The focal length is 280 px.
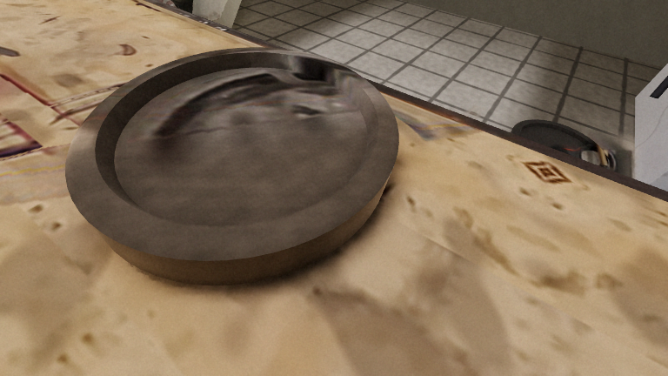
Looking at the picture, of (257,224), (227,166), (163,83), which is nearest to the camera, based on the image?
(257,224)

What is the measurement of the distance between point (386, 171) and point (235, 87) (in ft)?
0.278

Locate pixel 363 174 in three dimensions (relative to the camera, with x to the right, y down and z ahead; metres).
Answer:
(0.009, -0.004, 0.091)

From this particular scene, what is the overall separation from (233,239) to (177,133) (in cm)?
6.0

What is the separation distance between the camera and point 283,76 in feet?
0.462

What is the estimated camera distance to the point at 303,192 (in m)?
0.092

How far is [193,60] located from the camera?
13.2 cm

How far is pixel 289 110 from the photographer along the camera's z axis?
12.2cm

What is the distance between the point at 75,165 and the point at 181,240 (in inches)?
1.84

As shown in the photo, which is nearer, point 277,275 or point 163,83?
point 277,275

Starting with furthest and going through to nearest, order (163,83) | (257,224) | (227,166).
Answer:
(163,83), (227,166), (257,224)

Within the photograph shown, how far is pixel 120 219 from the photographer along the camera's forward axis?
2.91 inches

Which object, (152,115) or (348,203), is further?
(152,115)

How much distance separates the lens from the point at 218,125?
11.2cm

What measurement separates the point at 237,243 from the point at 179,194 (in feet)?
0.104

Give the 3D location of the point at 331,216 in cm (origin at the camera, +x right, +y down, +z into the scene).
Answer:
(-0.1, 0.8, 7.9)

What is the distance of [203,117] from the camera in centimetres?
11.5

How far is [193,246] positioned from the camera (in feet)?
0.231

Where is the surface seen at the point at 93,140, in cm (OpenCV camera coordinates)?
(-7.9, -1.6, 9.3)

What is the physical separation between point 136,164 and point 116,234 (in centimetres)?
3.3

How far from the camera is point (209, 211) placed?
0.085m

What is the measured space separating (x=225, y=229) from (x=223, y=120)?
0.191ft

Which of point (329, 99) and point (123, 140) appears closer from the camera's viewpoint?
point (123, 140)
